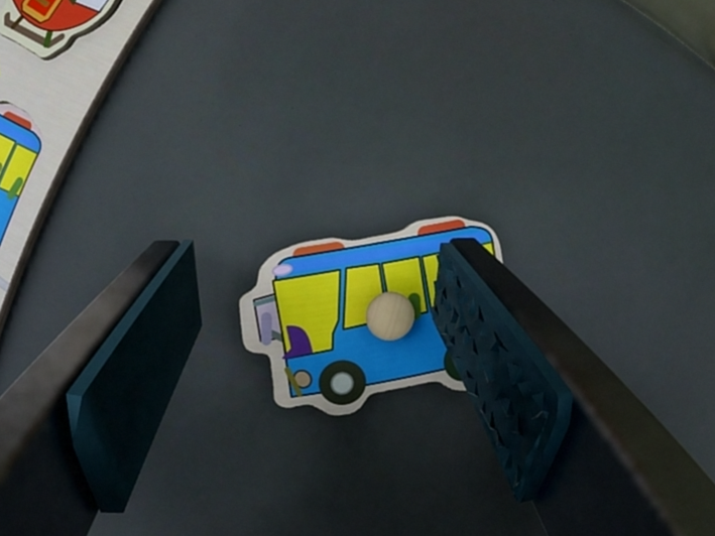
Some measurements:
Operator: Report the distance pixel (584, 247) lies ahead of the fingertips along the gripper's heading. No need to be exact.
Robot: 4 centimetres
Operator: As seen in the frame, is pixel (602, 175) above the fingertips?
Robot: yes
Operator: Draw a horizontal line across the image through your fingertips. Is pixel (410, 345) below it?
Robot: yes
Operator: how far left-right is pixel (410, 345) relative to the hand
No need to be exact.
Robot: 3 centimetres to the right
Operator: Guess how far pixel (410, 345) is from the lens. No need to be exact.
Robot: 13 centimetres
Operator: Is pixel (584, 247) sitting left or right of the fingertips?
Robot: right
